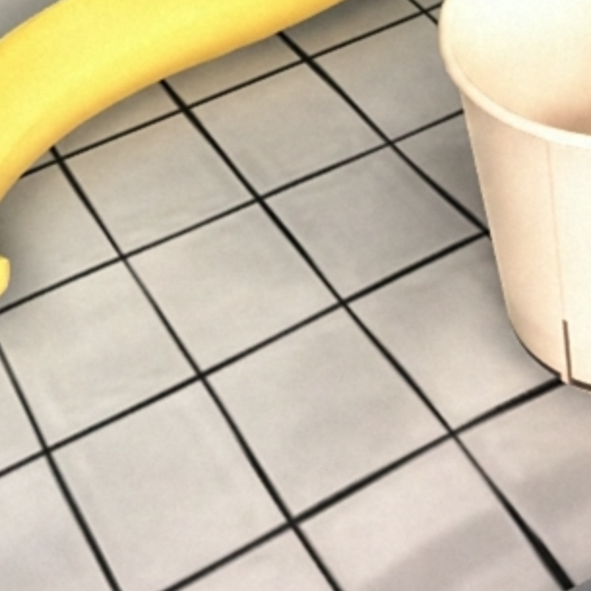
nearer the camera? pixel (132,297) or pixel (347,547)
Pixel (347,547) is in front.
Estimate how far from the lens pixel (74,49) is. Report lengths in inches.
Pixel (74,49) sits about 14.8 inches away.
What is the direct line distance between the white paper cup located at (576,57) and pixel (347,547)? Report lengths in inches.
Somewhere around 4.6 inches.
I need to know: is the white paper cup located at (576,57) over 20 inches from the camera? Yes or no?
no
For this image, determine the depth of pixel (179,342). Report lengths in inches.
That's 13.0 inches.
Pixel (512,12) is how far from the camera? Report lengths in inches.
Somewhere near 11.5 inches.
